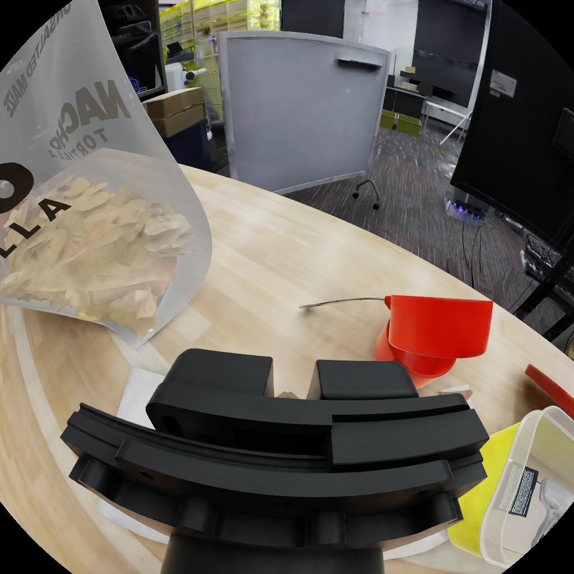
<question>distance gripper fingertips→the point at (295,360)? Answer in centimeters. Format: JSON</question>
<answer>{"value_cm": 4.3}</answer>
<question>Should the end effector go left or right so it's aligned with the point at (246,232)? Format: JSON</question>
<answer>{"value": "left"}</answer>
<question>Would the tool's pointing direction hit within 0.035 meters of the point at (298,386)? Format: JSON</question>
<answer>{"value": true}</answer>
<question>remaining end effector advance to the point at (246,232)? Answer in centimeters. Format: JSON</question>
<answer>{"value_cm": 17.8}</answer>
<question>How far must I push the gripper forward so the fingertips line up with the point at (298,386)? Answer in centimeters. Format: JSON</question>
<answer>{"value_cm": 2.4}</answer>
